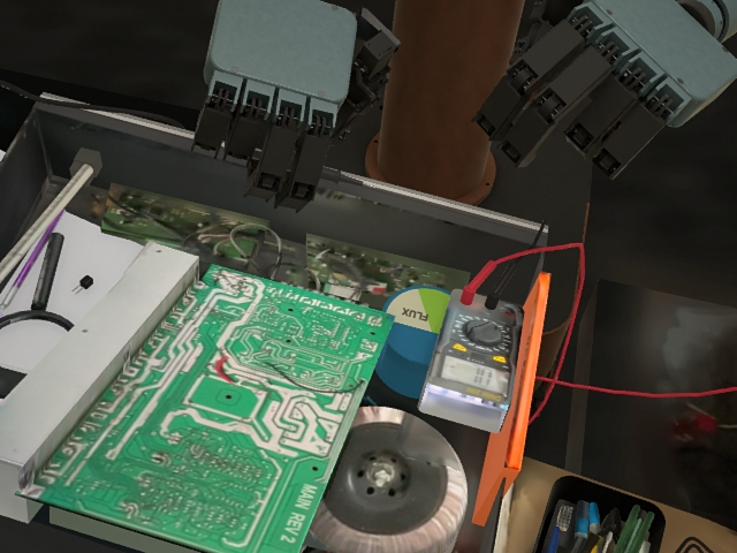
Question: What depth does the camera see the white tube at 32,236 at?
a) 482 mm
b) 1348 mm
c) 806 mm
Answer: c

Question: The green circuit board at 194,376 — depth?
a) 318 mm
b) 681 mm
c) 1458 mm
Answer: b

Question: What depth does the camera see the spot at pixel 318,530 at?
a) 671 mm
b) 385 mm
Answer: a

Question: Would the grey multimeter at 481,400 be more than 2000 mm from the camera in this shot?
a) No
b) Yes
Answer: a

